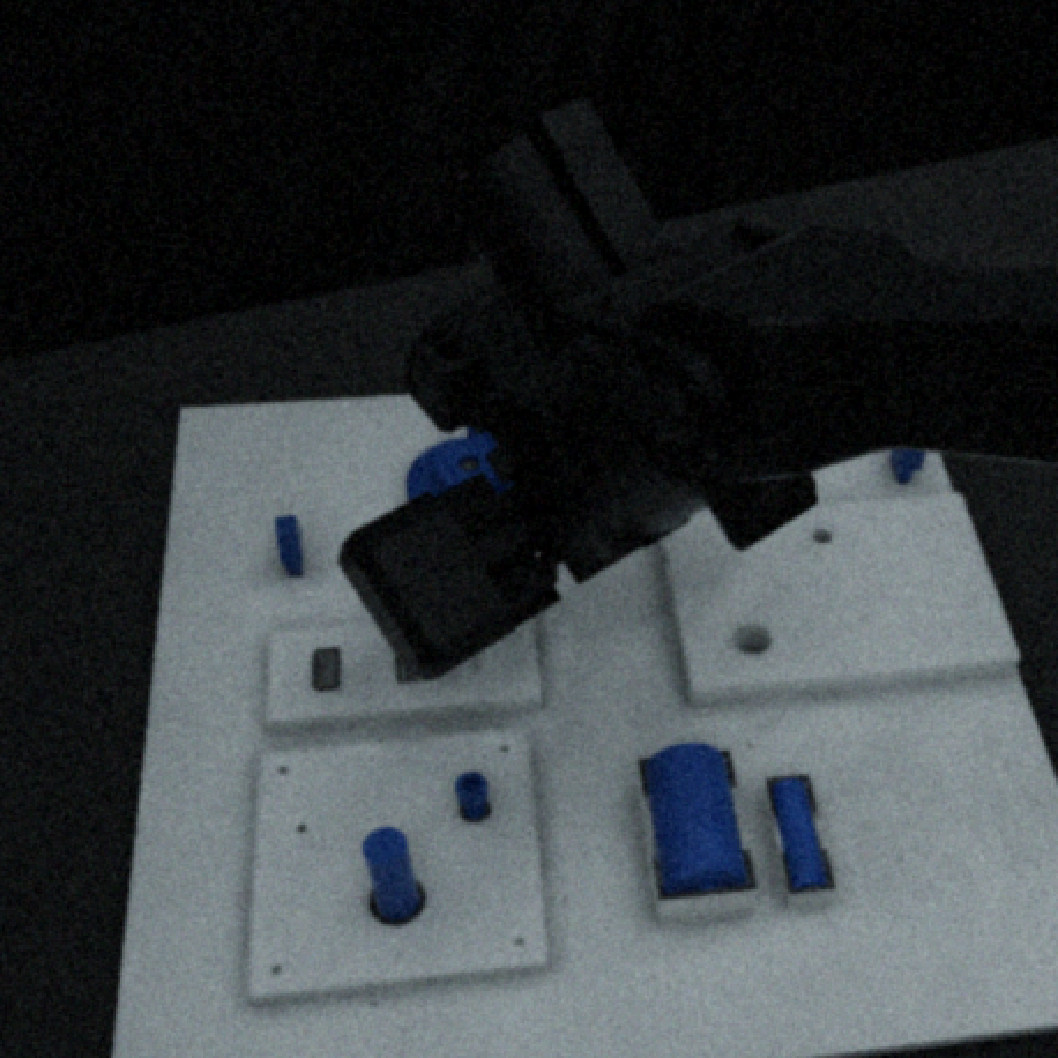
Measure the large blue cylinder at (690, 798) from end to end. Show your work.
True span ≈ 6.1 cm
Endpoints: (681, 743), (705, 889)
Span in pixels = √((705 − 681)² + (889 − 743)²) = 148 px
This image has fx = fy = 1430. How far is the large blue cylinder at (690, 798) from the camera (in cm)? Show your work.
Distance = focal length × true span ÷ span in pixels = 1430 × 6.1 ÷ 148 = 58.9 cm
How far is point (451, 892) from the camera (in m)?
0.559
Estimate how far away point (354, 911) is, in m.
0.551
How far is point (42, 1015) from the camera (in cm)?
53.3
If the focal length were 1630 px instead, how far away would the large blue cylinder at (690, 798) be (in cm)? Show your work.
Distance = focal length × true span ÷ span in pixels = 1630 × 6.1 ÷ 148 = 67.2 cm
